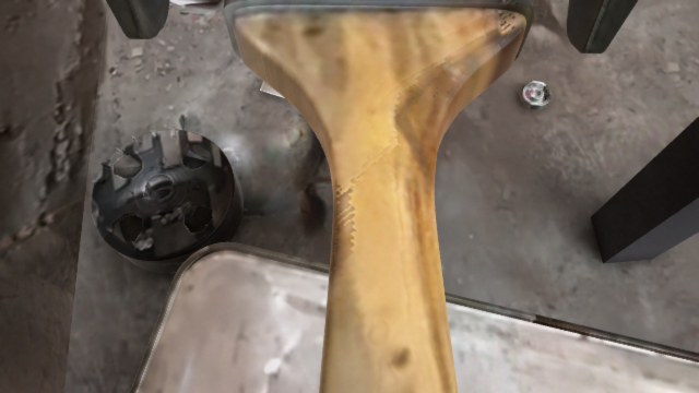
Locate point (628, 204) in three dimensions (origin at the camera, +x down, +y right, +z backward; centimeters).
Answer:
(0.6, 21.1, -41.6)

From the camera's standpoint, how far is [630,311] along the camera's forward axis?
45.1cm

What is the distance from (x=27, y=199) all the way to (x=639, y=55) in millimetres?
564

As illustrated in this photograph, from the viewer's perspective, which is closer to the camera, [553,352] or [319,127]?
[319,127]

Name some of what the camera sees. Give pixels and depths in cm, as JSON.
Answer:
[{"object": "bottle cap", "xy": [535, 92], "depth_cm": 52.7}]

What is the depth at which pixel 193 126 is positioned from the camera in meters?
0.528

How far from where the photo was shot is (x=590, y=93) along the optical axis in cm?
53.2

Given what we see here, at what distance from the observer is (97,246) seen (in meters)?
0.483

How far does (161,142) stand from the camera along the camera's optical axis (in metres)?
0.473

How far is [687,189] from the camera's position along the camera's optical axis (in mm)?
343

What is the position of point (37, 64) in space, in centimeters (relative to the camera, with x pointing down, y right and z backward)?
(-10.6, -25.1, -44.3)

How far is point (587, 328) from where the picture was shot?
7.55 inches

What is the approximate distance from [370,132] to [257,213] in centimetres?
40.0

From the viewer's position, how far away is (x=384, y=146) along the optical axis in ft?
0.328

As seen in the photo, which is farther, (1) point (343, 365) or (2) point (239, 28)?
(2) point (239, 28)

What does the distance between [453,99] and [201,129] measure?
452mm

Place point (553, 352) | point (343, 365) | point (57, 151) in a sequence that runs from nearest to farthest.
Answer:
1. point (343, 365)
2. point (553, 352)
3. point (57, 151)

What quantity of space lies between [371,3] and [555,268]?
40.5cm
